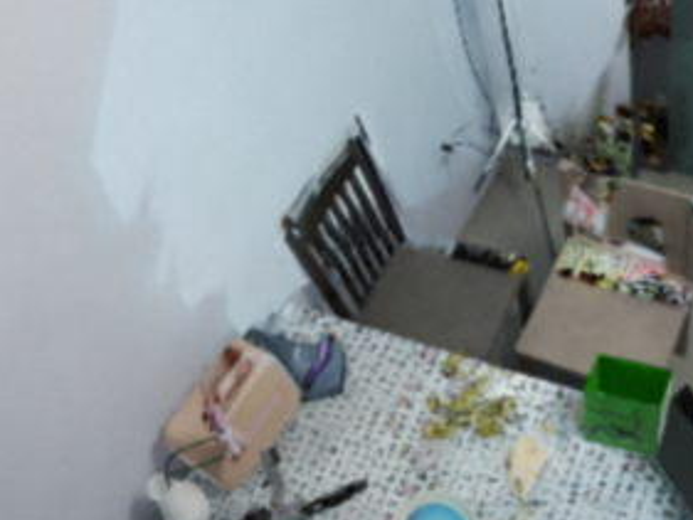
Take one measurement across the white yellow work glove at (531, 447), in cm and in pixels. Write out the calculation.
Real size: about 17.2 cm
Edge pixels: (510, 487), (545, 424)
Size in pixels = sqrt((545 - 510)^2 + (487 - 424)^2) = 72 px
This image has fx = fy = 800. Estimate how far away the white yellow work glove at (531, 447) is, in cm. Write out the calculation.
Distance from the camera = focal length * real size / size in pixels = 800 * 17.2 / 72 = 191.1 cm
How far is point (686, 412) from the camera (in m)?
1.628
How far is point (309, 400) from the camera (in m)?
2.077
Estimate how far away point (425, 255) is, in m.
2.597
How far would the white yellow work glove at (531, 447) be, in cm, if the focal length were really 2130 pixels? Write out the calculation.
Distance from the camera = focal length * real size / size in pixels = 2130 * 17.2 / 72 = 508.8 cm
